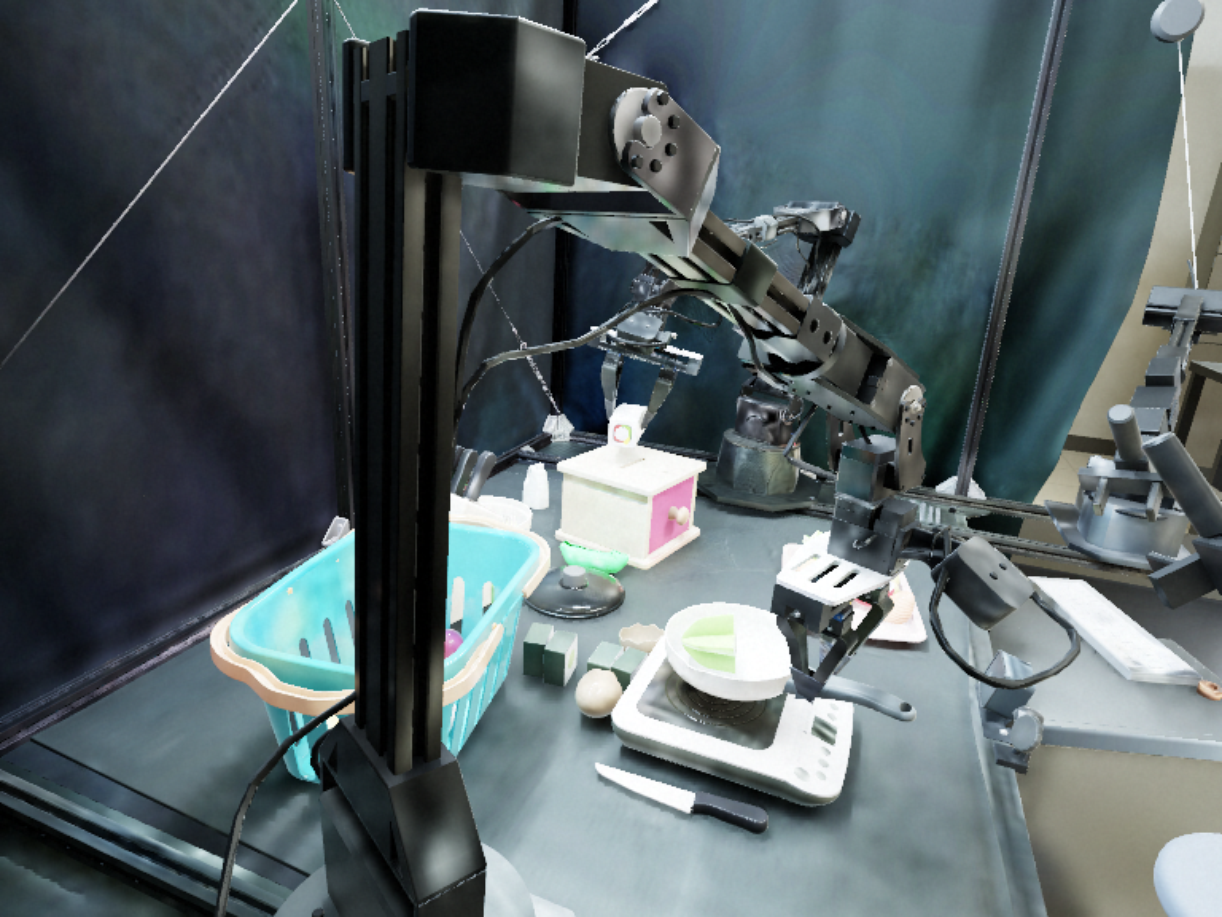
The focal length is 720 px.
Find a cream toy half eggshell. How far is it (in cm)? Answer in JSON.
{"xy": [600, 688], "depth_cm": 60.3}
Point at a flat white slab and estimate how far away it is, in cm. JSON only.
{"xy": [1116, 645], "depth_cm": 124.4}
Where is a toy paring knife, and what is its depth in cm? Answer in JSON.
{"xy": [729, 814], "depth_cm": 51.7}
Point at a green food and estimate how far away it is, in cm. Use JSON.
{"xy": [716, 636], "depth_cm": 59.7}
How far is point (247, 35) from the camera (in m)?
0.672
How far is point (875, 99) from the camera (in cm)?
110.9
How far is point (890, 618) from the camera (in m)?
0.802
